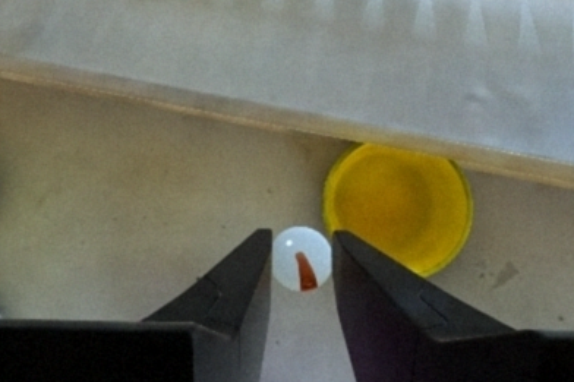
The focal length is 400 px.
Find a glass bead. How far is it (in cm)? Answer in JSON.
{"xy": [308, 258], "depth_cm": 10.6}
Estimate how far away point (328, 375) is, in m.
0.17
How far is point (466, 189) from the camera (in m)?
0.16
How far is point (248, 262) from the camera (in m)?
0.08
